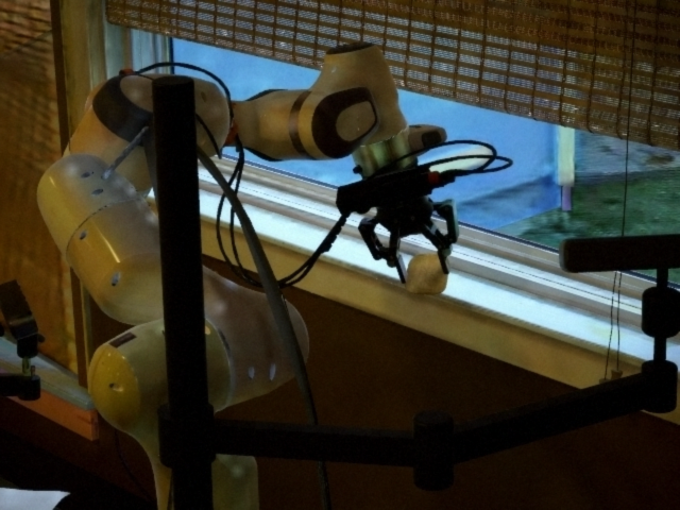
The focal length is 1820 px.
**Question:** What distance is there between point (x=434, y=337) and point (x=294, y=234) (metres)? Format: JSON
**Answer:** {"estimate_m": 0.33}

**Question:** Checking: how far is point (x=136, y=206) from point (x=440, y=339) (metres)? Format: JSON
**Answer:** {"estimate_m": 0.82}

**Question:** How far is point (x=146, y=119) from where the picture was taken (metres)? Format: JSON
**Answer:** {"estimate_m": 2.04}

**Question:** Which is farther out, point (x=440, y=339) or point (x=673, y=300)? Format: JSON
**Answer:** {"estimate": "point (x=440, y=339)"}

